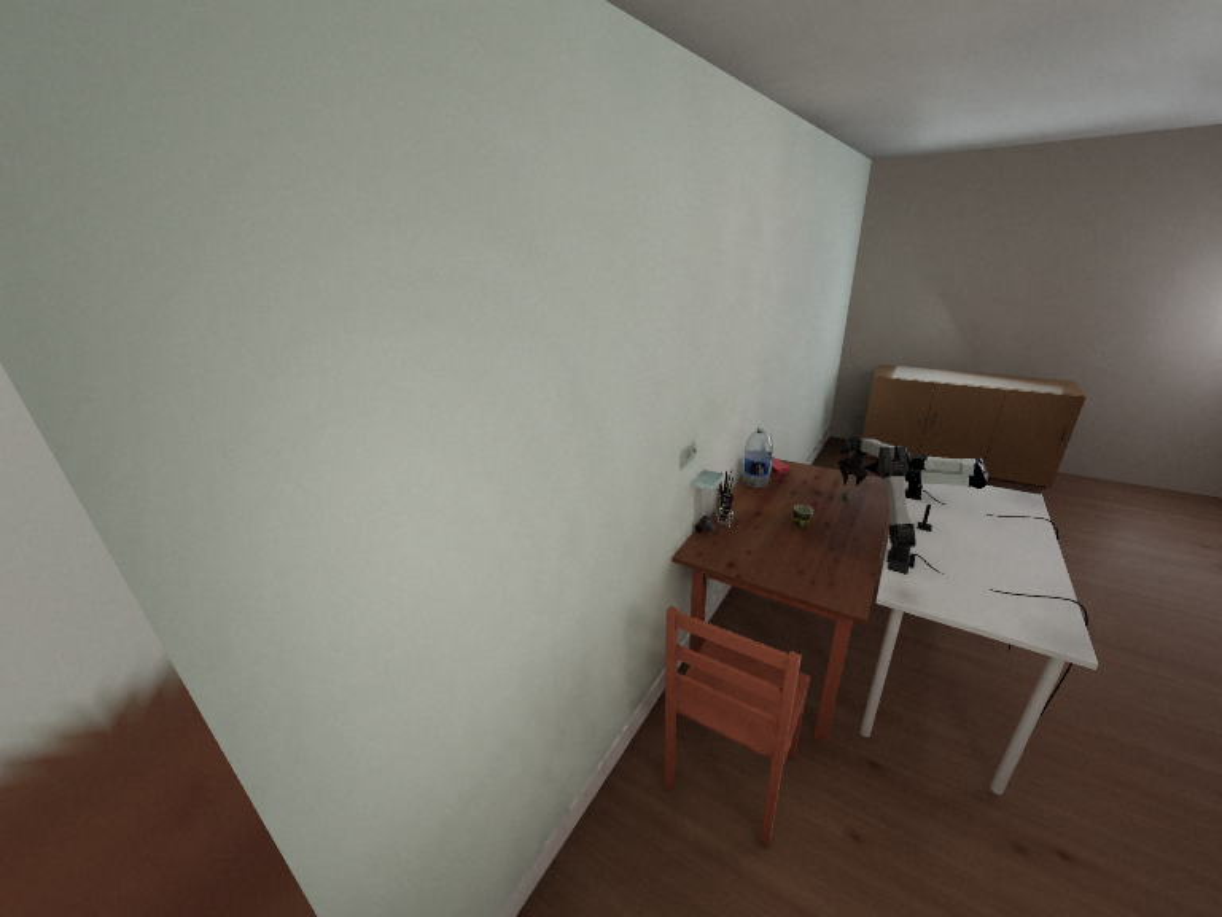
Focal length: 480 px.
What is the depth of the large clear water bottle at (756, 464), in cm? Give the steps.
Actual span: about 30.1 cm
Opposite edges: (755, 486), (760, 431)
Apparent span = sqrt((760 - 755)^2 + (486 - 431)^2) = 55 px
Depth = focal length * actual span / apparent span = 480 * 30.1 / 55 = 262.7 cm
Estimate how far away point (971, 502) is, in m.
2.353
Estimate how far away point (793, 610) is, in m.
2.794
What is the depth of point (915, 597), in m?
1.770
